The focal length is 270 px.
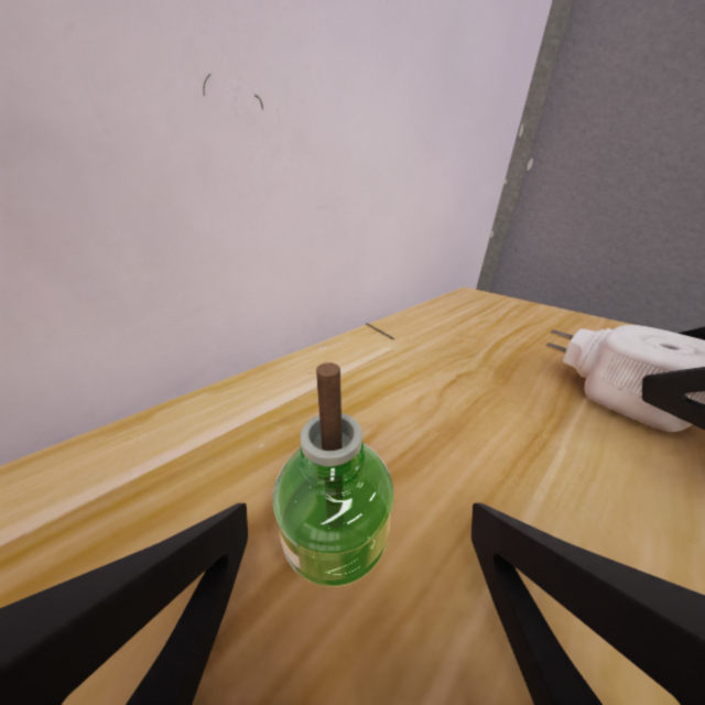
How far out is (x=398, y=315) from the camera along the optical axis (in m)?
0.34

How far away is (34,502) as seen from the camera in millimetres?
130

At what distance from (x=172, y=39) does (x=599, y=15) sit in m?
0.58

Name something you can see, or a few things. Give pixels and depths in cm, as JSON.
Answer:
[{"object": "green liquid bottle", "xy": [351, 511], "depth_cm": 9.0}]

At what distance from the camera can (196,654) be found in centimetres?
6.5

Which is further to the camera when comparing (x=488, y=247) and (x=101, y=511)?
(x=488, y=247)

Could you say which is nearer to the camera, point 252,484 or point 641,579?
point 641,579

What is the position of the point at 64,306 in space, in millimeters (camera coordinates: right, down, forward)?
(-171, -27, 162)

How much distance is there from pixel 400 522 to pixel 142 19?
28.2 centimetres

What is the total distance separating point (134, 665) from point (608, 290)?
2.194 feet

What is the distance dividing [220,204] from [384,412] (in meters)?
0.19

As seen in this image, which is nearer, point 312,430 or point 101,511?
point 312,430

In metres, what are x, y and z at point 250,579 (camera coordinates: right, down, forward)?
(-0.039, 0.086, 0.104)

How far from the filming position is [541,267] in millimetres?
526

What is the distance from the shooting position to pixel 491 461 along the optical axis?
0.496ft

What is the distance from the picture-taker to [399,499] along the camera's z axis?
132 millimetres

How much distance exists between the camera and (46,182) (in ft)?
0.46

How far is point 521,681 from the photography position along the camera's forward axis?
3.24 inches
